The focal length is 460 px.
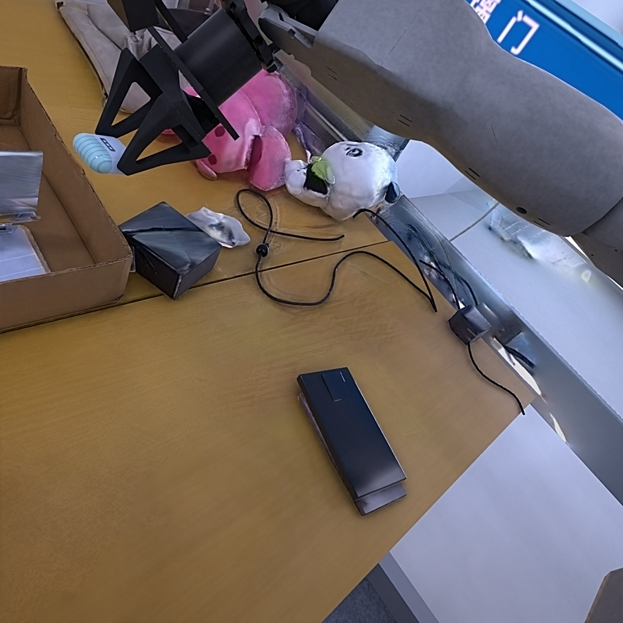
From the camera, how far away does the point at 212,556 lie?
422mm

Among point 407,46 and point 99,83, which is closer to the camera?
point 407,46

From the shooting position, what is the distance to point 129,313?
1.801 feet

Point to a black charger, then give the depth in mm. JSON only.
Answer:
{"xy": [461, 323], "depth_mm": 812}

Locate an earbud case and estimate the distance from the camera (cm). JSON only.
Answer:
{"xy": [101, 150], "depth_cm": 40.0}

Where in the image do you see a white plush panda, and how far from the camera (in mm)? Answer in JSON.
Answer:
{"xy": [371, 177], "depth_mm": 808}

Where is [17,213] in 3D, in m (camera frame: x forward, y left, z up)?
(0.499, 0.316, 0.105)

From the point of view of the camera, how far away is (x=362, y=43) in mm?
361

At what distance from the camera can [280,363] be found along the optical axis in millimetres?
604

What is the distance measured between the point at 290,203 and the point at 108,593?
0.663 meters

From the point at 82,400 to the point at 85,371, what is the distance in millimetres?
35

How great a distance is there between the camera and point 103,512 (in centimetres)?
40.5

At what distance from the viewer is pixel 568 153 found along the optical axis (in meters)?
0.360

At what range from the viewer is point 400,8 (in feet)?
1.187

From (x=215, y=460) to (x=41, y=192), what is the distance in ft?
1.354

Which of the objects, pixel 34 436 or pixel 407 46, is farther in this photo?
pixel 34 436

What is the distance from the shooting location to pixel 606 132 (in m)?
0.360

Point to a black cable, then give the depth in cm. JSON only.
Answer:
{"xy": [263, 253], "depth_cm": 72.1}

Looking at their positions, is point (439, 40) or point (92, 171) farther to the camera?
point (92, 171)

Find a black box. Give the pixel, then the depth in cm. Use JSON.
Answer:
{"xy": [175, 259], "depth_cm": 56.7}

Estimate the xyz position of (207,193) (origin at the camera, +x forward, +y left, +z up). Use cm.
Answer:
(76.8, 17.2, 19.4)

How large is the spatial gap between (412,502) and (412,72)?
1.514 feet
